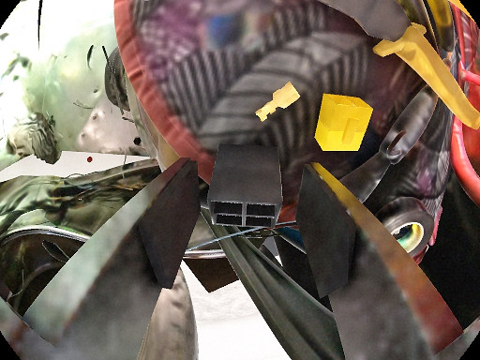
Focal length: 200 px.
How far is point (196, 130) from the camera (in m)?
0.09
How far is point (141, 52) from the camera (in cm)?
6.8
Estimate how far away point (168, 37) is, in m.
0.06
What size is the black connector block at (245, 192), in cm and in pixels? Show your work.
Real size ≈ 3.7 cm
Opposite edges: (243, 226), (248, 145)
Apparent size = √((248 - 243)² + (226 - 145)²) = 81 px
